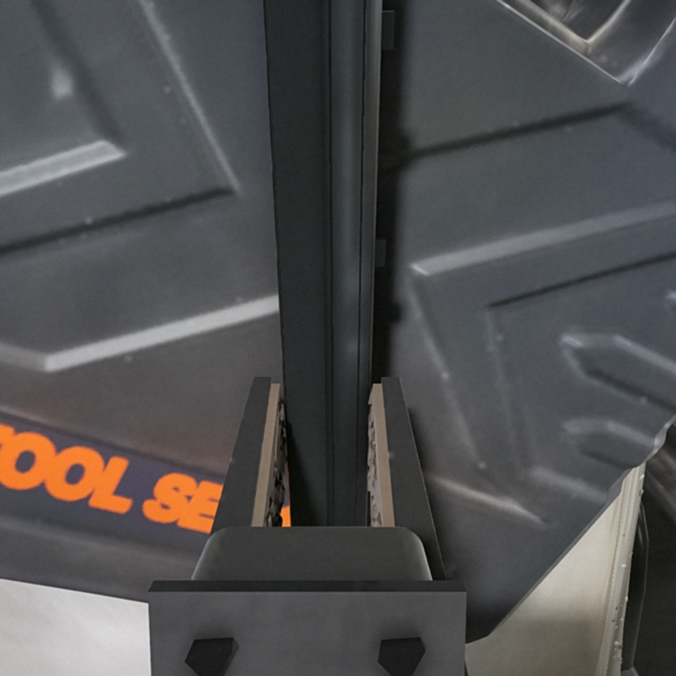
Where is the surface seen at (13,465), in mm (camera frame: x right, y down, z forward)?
(-86, 34, 187)

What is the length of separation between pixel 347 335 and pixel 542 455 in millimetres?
111

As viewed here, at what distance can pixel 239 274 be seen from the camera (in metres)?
0.174

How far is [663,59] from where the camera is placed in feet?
0.542

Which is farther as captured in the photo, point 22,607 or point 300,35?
point 22,607

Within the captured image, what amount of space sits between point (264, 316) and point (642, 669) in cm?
62.6

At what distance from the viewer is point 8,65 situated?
0.459 feet

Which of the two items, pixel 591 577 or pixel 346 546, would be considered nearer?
pixel 346 546

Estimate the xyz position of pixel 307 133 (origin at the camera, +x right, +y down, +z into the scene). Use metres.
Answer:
(-0.005, -0.037, 0.126)

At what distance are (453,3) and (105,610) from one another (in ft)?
0.979

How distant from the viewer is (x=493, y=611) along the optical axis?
0.864 ft

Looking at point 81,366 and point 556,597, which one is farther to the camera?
point 556,597

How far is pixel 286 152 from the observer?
0.419ft

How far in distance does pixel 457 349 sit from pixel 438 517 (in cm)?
6.5

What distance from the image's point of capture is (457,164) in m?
0.172

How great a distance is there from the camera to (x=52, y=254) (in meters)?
0.162

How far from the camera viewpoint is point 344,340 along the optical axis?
0.148m
